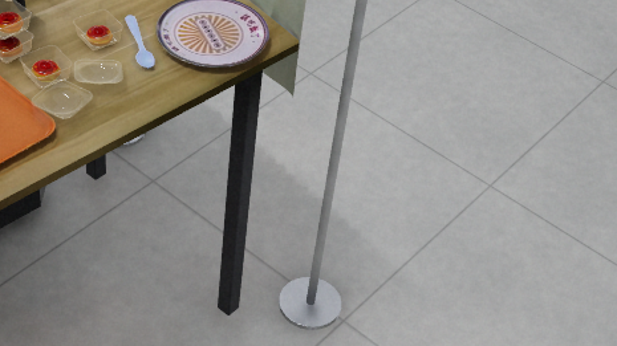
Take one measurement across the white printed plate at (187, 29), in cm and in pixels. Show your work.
True size ≈ 19.8 cm
Edge pixels: (155, 31), (269, 31)
Apparent size = 269 - 155 = 114 px
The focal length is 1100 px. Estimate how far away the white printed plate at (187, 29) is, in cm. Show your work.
Depth = focal length * true size / apparent size = 1100 * 19.8 / 114 = 191.1 cm
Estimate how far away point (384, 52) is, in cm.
316.0
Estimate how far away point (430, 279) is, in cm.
256.0
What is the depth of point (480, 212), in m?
2.73
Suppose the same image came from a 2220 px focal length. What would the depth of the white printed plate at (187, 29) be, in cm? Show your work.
Depth = focal length * true size / apparent size = 2220 * 19.8 / 114 = 385.6 cm
